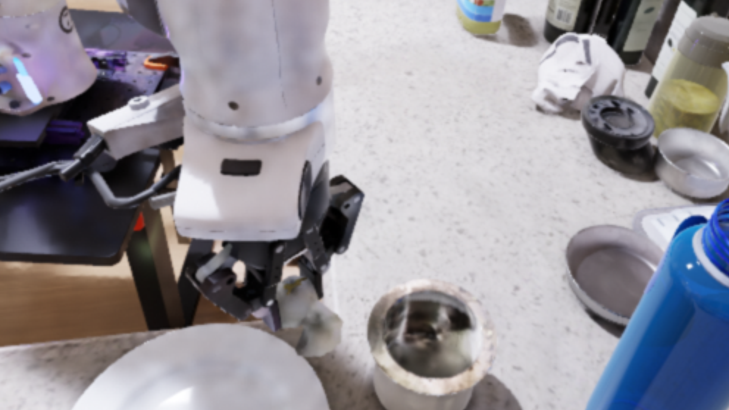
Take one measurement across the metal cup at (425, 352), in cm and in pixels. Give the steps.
Actual size ≈ 11.0 cm
Opposite edges: (375, 360), (498, 342)
Apparent size = √((498 − 375)² + (360 − 342)²) = 124 px
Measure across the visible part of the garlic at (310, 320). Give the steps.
Actual size ≈ 6.5 cm
Opposite edges: (288, 277), (327, 352)
Apparent size = √((327 − 288)² + (352 − 277)²) = 85 px
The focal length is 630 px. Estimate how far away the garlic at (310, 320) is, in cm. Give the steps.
Distance = focal length × actual size / apparent size = 630 × 6.5 / 85 = 48.2 cm
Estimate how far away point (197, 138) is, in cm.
34.1
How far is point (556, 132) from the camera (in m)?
0.928
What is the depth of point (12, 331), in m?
1.527
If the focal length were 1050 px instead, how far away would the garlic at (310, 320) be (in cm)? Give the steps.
Distance = focal length × actual size / apparent size = 1050 × 6.5 / 85 = 80.3 cm
